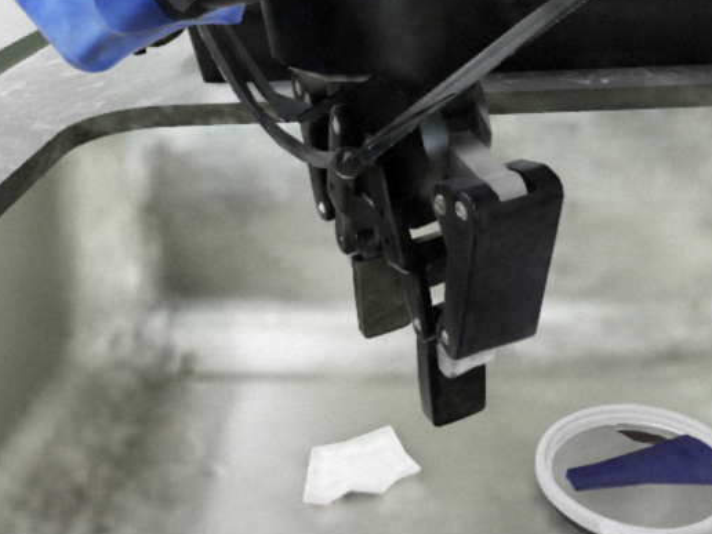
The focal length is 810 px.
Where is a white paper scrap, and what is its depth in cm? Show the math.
Pixel: (347, 464)
Opposite edges: (306, 482), (406, 453)
Apparent span = √((406 − 306)² + (482 − 453)²) = 104 px
True span ≈ 5.1 cm
Depth = focal length × true span / apparent span = 810 × 5.1 / 104 = 39.7 cm
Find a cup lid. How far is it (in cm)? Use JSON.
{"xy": [687, 505], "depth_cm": 34.4}
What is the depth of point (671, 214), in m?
0.436
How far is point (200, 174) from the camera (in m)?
0.448
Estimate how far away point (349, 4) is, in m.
0.206
